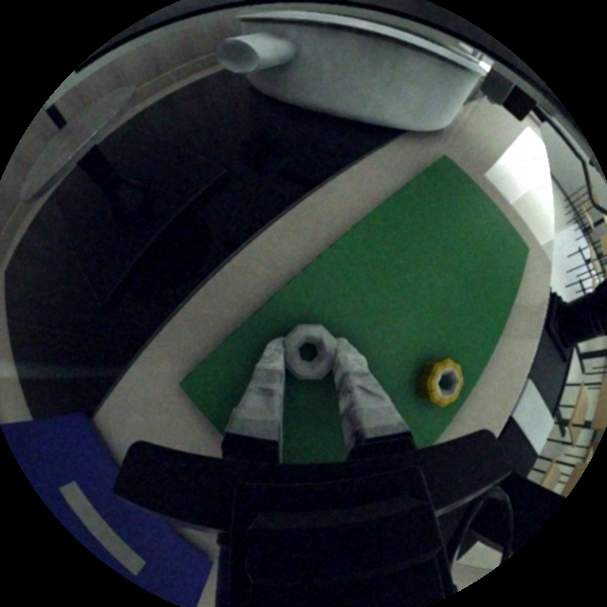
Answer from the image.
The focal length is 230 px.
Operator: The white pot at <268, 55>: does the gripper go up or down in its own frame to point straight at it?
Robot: up
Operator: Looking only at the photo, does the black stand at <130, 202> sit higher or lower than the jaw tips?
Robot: higher
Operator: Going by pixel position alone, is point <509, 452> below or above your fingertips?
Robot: below
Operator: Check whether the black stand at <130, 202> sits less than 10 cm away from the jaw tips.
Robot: no
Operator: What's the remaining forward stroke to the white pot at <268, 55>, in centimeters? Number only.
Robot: 9.0
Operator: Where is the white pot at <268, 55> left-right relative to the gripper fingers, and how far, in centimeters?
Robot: left: 2.9
